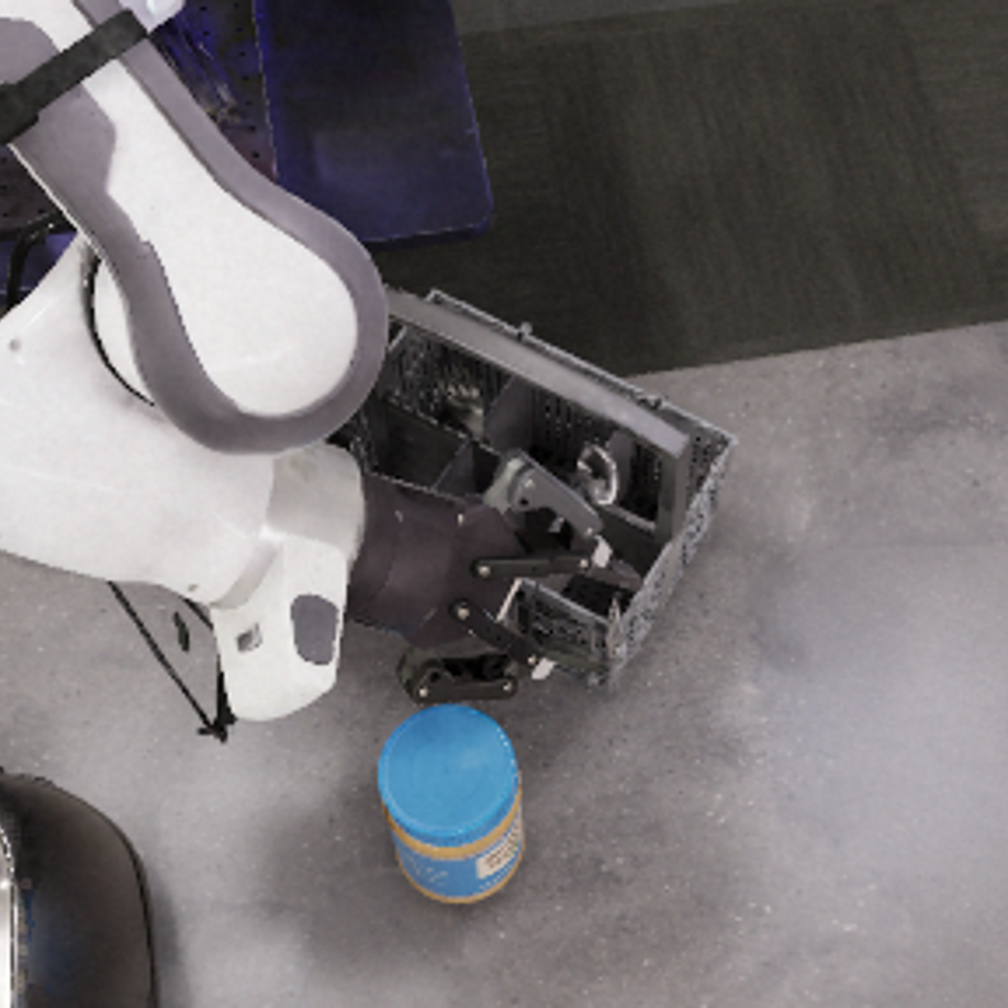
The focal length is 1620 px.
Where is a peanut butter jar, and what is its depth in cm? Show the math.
Position in the image: (488, 862)
Edges: (399, 858), (524, 832)
Span in pixels = √((524 - 399)² + (858 - 832)²) = 128 px
Physical span ≈ 7.0 cm
Depth = focal length × physical span / span in pixels = 1620 × 7.0 / 128 = 88.6 cm
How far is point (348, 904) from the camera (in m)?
0.942
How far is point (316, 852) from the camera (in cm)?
95.6
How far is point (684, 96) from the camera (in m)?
2.539
